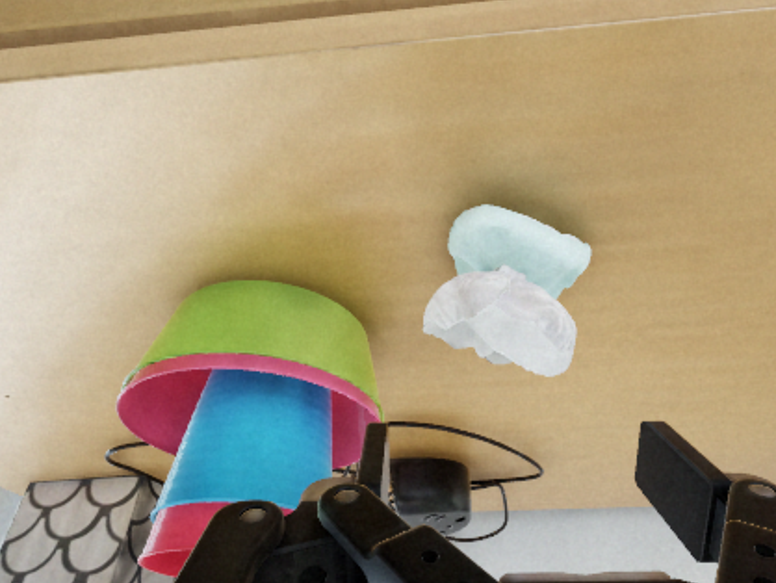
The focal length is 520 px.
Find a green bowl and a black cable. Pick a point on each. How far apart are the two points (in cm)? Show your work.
Green bowl: at (294, 322), depth ≈ 22.0 cm
Black cable: at (478, 483), depth ≈ 44.9 cm
Gap in the image plane ≈ 17.3 cm
Depth gap = 44.9 − 22.0 = 22.9 cm
Total distance = √(gap in the image plane² + depth gap²) = √(17.3² + 22.9²) = 28.7 cm
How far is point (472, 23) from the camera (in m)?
0.152
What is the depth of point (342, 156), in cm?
18.1
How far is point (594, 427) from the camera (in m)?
0.368
